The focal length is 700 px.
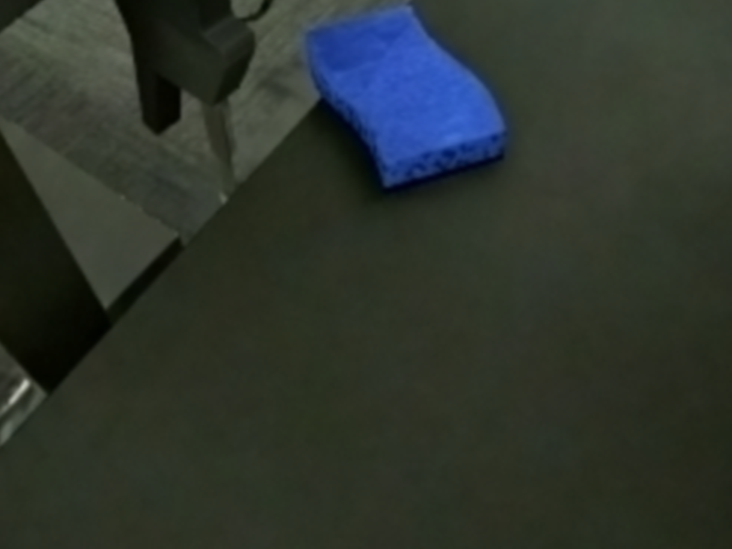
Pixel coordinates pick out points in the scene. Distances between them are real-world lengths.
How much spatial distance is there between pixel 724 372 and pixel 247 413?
7.59 inches

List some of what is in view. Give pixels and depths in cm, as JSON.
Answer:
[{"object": "blue wavy slab", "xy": [425, 111], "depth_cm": 35.1}]

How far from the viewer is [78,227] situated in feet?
2.913

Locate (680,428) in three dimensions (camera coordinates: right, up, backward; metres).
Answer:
(0.114, -0.055, -0.301)

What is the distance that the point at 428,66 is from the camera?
368 mm

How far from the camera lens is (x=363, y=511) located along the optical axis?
0.279 metres

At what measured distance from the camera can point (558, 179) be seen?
0.360 meters

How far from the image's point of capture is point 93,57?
4.656ft

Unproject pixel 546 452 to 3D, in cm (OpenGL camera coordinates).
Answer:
(6.3, -6.5, -29.4)

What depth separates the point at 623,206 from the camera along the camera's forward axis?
0.353 m

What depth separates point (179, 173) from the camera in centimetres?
126.6

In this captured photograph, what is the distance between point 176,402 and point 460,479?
4.63 inches

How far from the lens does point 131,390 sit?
29.7cm
